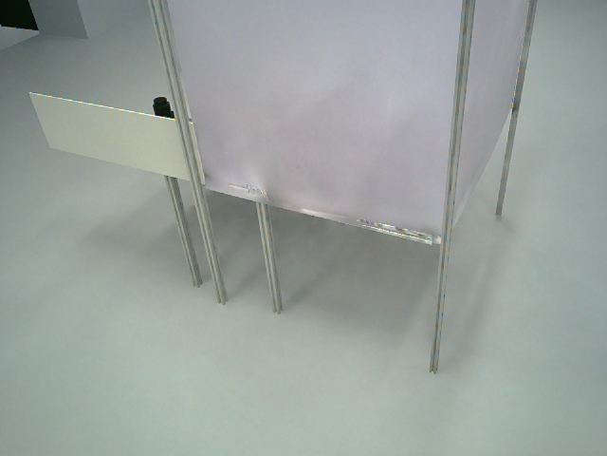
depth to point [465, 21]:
1.58 m
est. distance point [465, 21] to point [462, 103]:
0.24 m
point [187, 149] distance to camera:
2.37 m
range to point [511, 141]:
3.03 m
